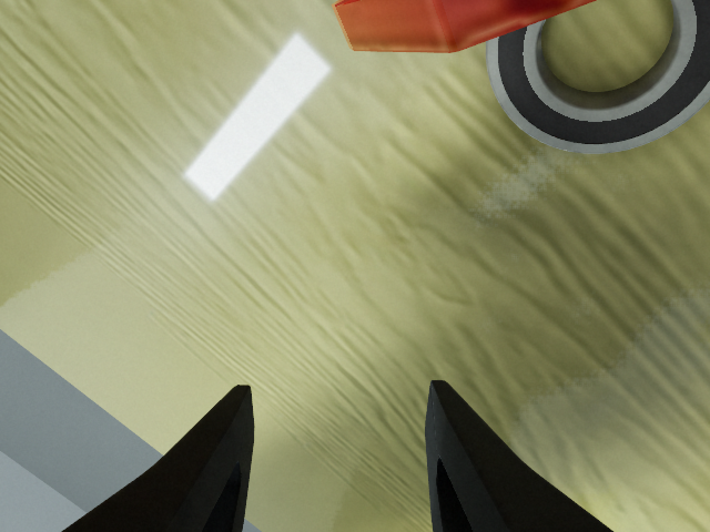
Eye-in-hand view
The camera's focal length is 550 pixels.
The range from the camera to the spot at pixel (174, 241) is 238 mm.
distance from the spot at pixel (27, 308) to the spot at pixel (292, 236) is roughly 198 mm
Between the spot at pixel (445, 319) and the spot at pixel (27, 308), the greater distance from the camera belongs to the spot at pixel (27, 308).
The estimated depth of the spot at pixel (292, 236) from the camera is 213 mm.
Relative to the camera, the spot at pixel (397, 235) sits at a depth of 196 mm.
